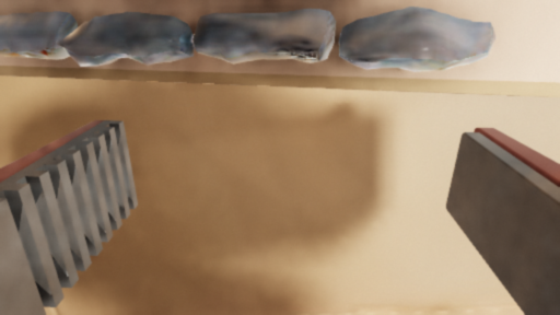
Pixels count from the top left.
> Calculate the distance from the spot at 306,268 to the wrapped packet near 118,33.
149 millimetres
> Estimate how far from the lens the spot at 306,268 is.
180 millimetres
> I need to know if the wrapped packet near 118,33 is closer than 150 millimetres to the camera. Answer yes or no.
yes
